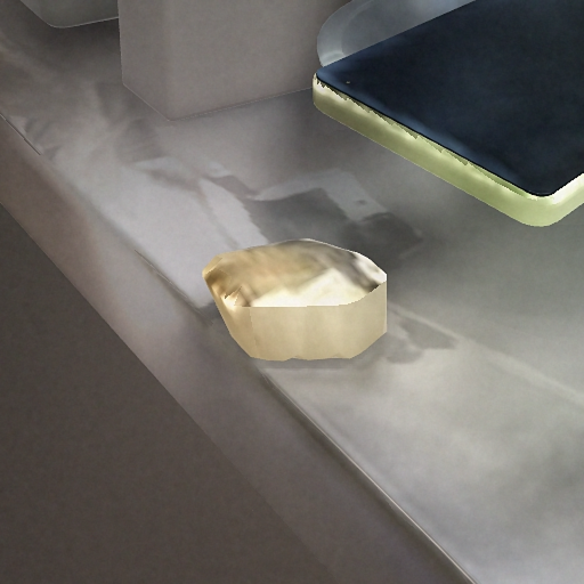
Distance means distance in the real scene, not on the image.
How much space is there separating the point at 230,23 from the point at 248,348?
15.4 centimetres

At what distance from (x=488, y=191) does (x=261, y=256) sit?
0.061m

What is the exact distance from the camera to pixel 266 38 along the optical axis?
47.5cm

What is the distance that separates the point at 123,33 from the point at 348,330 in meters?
0.181

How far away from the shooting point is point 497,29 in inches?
16.15

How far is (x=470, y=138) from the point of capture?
1.170ft

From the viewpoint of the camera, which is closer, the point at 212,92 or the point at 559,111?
the point at 559,111

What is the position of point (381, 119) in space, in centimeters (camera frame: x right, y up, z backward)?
(2.4, 4.6, -36.3)

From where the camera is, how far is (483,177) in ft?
1.136

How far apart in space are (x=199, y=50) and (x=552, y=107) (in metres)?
0.139

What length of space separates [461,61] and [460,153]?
0.051m

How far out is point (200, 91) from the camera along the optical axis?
1.545ft

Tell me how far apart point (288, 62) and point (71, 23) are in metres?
0.105

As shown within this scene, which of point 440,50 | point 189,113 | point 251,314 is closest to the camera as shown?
point 251,314

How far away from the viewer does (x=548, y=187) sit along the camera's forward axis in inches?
13.45

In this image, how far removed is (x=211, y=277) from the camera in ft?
1.179

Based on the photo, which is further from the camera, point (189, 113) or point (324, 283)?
point (189, 113)

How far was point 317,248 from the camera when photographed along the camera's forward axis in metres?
0.364

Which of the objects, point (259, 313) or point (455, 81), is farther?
point (455, 81)

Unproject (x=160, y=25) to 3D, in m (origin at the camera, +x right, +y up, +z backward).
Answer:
(-0.043, 0.088, -0.454)

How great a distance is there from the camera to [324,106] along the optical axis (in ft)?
1.232

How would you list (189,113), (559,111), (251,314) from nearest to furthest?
(251,314)
(559,111)
(189,113)

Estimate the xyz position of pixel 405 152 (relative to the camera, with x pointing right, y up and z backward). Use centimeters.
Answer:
(3.0, 3.7, -36.1)
